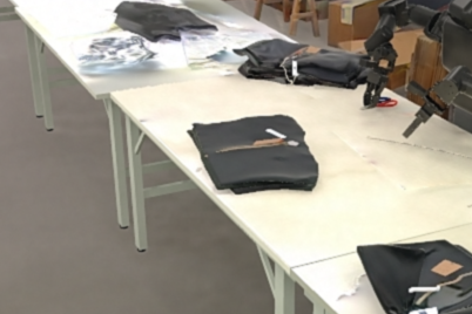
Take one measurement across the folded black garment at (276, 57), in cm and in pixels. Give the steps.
Physical size ≈ 61.5 cm
Edges: (232, 49), (353, 71)
Size in pixels = √((353 − 232)² + (71 − 49)²) = 123 px
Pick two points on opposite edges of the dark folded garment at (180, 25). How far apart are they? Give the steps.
Physical size ≈ 60.6 cm
Edges: (116, 17), (216, 30)
Size in pixels = √((216 − 116)² + (30 − 17)²) = 101 px
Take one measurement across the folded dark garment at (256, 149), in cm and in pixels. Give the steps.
Physical size ≈ 39.8 cm
Edges: (204, 151), (308, 148)
Size in pixels = √((308 − 204)² + (151 − 148)²) = 104 px
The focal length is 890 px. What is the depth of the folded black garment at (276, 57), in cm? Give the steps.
Depth = focal length × physical size ÷ size in pixels = 890 × 61.5 ÷ 123 = 445.0 cm
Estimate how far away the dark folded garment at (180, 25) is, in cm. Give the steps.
Depth = focal length × physical size ÷ size in pixels = 890 × 60.6 ÷ 101 = 534.0 cm
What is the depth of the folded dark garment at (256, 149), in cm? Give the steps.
Depth = focal length × physical size ÷ size in pixels = 890 × 39.8 ÷ 104 = 340.6 cm
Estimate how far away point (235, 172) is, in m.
3.22
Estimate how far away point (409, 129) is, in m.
3.52
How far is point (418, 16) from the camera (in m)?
3.96
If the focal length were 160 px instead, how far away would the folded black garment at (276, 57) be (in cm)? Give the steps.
Depth = focal length × physical size ÷ size in pixels = 160 × 61.5 ÷ 123 = 80.0 cm
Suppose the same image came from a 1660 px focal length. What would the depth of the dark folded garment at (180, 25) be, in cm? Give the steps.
Depth = focal length × physical size ÷ size in pixels = 1660 × 60.6 ÷ 101 = 996.0 cm
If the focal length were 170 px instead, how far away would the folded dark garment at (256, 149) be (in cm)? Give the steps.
Depth = focal length × physical size ÷ size in pixels = 170 × 39.8 ÷ 104 = 65.1 cm
